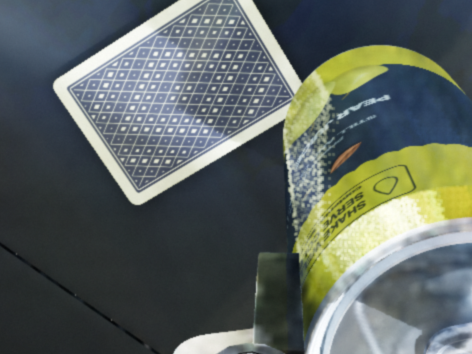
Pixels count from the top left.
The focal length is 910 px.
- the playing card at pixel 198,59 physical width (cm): 6
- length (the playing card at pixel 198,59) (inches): 3
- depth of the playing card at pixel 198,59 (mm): 367
